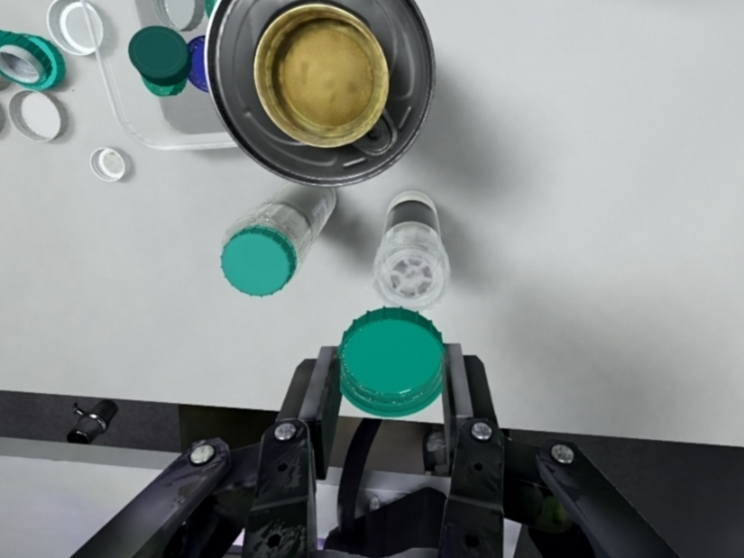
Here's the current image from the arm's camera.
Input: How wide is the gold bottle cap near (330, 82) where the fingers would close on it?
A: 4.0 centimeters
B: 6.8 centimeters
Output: A
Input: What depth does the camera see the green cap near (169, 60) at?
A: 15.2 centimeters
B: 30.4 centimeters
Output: B
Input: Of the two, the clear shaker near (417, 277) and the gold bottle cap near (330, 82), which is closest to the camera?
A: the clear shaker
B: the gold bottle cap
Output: B
